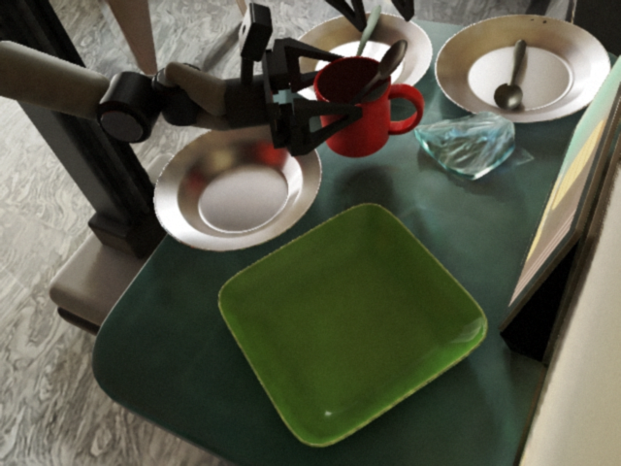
Q1. Compute the norm of the vector from the point at (529, 184) to the point at (37, 394). (Unit: m) No need to be exact.
A1. Looks like 1.22 m.

Q2. Looking at this photo, what's the depth of the green square tray at pixel (375, 319) in m? No need to be exact.
A2. It's roughly 0.61 m from the lens.

Q3. how far away is the metal spoon at pixel (389, 63) from the camera in this shot
(Unit: m) No need to be exact.
A3. It's about 0.67 m away.

Q4. Say the depth of the black tablet at pixel (532, 319). (Unit: m) No need to be exact.
A4. I'd estimate 0.57 m.

